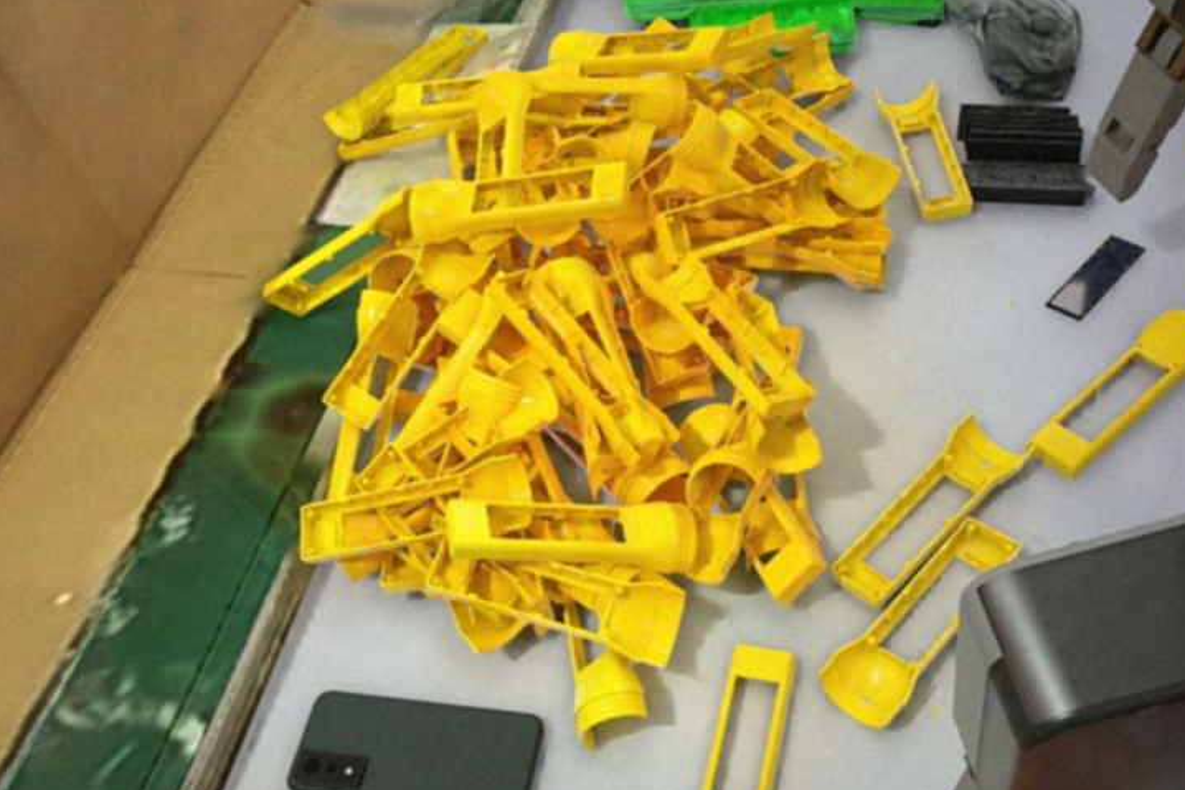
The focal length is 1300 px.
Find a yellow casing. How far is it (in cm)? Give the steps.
Location: (656, 523)
Endpoints: (447, 534), (696, 538)
Span in pixels = √((696 − 447)² + (538 − 534)²) = 249 px
Actual span ≈ 16.4 cm
Depth = focal length × actual span / span in pixels = 1300 × 16.4 / 249 = 85.6 cm
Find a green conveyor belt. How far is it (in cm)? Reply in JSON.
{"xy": [83, 742], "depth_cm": 83.4}
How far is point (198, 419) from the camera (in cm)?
100.2
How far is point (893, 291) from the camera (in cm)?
104.1
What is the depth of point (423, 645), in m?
0.902
